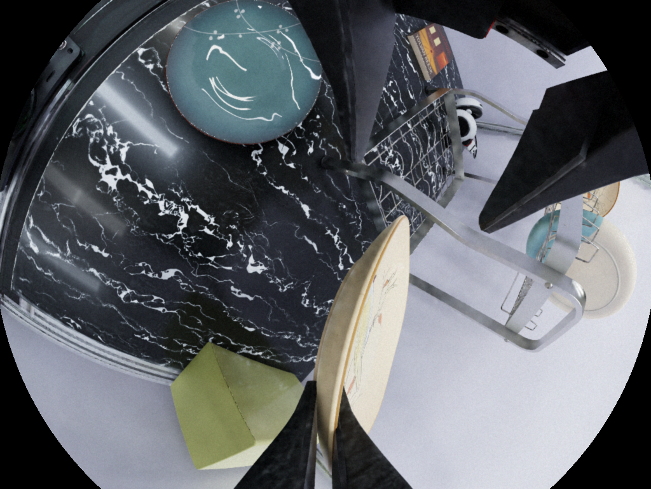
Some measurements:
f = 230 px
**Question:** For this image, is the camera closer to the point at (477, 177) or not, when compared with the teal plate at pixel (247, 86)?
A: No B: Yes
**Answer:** A

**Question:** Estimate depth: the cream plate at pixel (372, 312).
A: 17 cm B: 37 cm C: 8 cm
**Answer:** A

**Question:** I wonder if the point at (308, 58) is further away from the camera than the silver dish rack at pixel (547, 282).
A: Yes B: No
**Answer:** A

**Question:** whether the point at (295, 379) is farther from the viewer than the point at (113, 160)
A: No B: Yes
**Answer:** B

